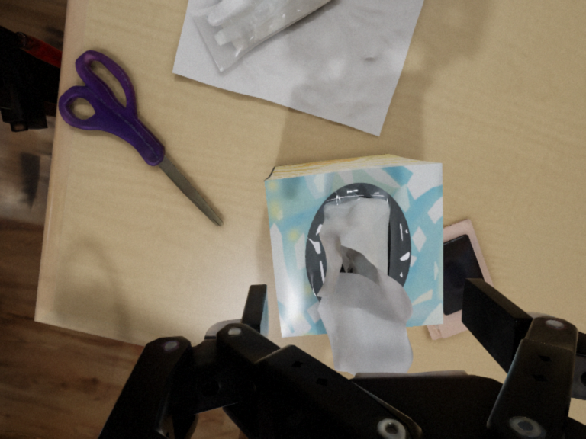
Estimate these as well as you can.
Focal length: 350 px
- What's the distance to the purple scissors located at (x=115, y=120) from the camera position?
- It's about 12.9 in away.
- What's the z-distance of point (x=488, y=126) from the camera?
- It's 13.3 in away.
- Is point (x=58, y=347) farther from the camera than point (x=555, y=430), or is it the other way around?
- Point (x=58, y=347) is more distant.
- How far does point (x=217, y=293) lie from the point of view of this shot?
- 14.8 in or so.
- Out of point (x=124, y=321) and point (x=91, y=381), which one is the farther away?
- Point (x=91, y=381) is the farther one.
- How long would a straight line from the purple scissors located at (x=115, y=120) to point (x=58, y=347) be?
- roughly 49.9 in
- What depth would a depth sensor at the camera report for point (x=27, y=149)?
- Approximately 43.5 in.
